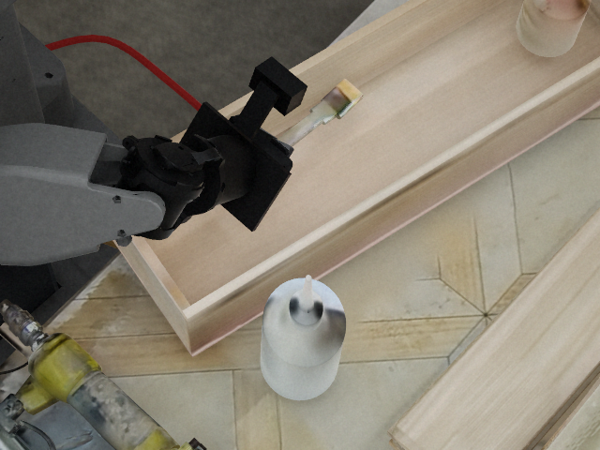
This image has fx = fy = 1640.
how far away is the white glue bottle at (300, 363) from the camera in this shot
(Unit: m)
Around 1.39 metres.
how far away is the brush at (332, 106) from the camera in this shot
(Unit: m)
Around 1.55 metres.
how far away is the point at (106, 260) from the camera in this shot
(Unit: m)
Around 2.02 metres.
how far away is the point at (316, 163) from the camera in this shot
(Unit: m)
Around 1.59 metres.
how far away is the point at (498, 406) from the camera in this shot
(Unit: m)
Around 1.43 metres.
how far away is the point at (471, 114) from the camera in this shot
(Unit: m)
Around 1.62 metres.
